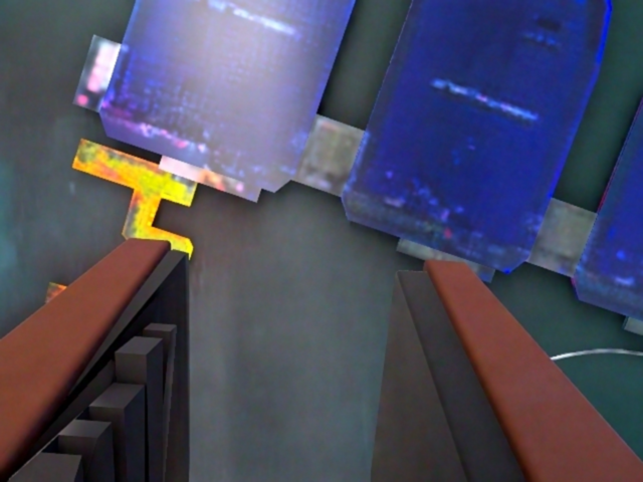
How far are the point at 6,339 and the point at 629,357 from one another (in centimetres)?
10.5

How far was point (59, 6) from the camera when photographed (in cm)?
10.2

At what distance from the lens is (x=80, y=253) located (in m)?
0.106

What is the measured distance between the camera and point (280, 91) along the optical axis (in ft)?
0.330

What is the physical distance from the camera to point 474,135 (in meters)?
0.102

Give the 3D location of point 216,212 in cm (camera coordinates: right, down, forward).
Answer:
(-1.8, -0.5, 10.6)

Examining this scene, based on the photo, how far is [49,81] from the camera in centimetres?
10.3

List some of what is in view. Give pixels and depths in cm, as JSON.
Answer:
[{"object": "silver wire", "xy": [574, 353], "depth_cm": 10.9}]

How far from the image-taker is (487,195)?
10.3cm

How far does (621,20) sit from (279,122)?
61mm

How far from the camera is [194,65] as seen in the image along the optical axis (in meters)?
0.100

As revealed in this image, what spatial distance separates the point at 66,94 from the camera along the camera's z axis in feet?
0.340

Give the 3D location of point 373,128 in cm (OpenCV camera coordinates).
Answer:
(0.9, -1.9, 10.2)

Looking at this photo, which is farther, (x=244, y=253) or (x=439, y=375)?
(x=244, y=253)

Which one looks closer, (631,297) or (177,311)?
(177,311)
